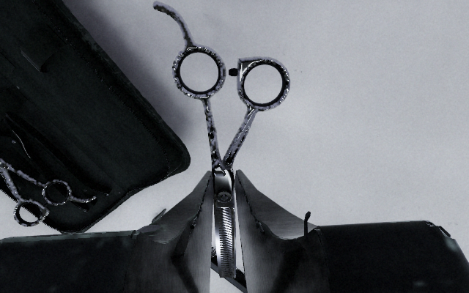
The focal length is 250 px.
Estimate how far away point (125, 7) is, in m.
0.21
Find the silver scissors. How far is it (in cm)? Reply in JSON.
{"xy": [15, 193], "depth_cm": 23.7}
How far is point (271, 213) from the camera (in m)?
0.08
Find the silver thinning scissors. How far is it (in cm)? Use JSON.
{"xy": [224, 189], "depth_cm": 14.4}
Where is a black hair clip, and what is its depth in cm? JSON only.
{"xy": [15, 141], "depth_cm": 22.9}
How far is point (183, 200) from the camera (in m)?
0.10
